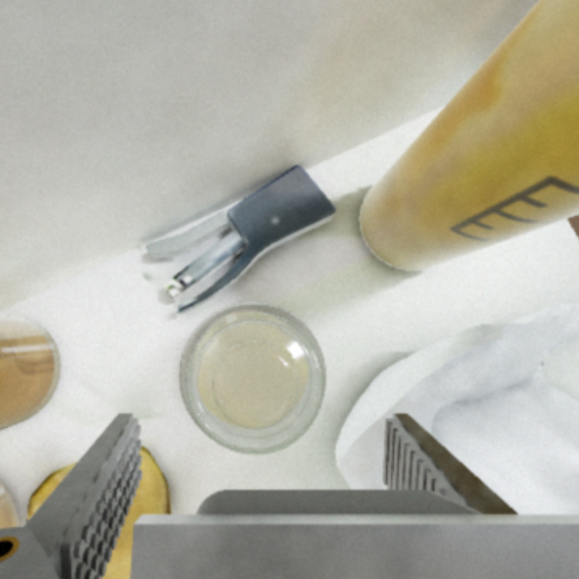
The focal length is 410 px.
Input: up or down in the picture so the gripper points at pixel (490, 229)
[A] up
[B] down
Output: A
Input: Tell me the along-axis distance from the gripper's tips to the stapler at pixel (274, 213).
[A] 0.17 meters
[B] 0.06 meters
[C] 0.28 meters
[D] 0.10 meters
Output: A
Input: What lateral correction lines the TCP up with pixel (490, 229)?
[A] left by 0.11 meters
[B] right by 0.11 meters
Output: B
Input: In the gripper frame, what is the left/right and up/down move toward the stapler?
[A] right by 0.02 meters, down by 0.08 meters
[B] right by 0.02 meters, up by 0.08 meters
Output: B
